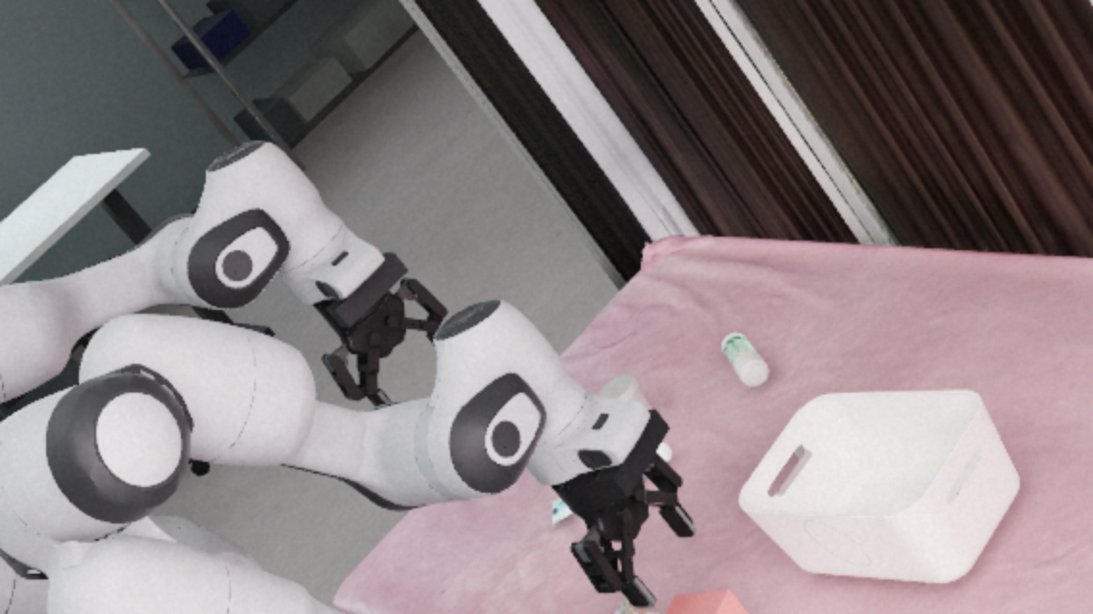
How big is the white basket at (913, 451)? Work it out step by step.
Real size ≈ 27.9 cm
Opposite edges: (743, 486), (1019, 486)
Apparent size = 1019 − 743 = 276 px
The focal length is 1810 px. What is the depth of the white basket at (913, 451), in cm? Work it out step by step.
Distance = focal length × real size / apparent size = 1810 × 27.9 / 276 = 183.0 cm
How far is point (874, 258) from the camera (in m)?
2.29
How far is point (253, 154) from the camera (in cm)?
186.9
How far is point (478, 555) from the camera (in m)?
2.33
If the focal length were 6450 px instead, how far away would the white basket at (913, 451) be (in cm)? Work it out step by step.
Distance = focal length × real size / apparent size = 6450 × 27.9 / 276 = 652.0 cm
